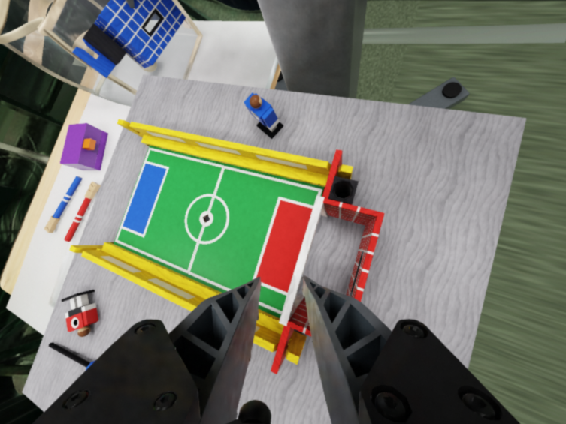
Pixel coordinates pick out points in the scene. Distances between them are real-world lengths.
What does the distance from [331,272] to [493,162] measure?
17.1cm

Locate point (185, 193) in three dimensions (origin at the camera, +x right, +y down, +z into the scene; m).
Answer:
(-0.115, -0.021, 0.253)

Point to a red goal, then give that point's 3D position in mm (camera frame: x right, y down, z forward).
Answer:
(337, 198), at (44, -11, 179)

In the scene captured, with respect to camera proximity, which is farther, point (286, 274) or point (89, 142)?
point (89, 142)

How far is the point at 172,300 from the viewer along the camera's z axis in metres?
0.203

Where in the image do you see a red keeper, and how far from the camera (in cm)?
(80, 311), 25.9 cm

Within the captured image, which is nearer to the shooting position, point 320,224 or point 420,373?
point 420,373

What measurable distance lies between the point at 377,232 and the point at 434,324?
0.368ft

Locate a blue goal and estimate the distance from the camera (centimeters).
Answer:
[125,26], 28.0 centimeters

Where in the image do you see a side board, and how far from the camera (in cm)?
(146, 272), 23.6 cm

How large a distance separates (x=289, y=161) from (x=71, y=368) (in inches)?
14.45

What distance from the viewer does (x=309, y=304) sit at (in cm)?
9.3

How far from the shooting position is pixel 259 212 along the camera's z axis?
22.6cm

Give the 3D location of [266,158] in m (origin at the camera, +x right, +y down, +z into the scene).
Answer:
(-0.017, -0.052, 0.211)

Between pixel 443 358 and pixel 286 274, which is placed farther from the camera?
pixel 286 274

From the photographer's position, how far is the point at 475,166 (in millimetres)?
193

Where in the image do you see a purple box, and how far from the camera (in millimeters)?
(80, 153), 476 millimeters

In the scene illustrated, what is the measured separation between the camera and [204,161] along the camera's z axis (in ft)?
0.829

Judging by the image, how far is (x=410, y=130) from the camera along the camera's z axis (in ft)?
0.691

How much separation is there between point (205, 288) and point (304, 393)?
0.438 ft

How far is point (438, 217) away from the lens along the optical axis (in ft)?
0.637

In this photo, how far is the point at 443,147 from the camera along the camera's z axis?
0.201m
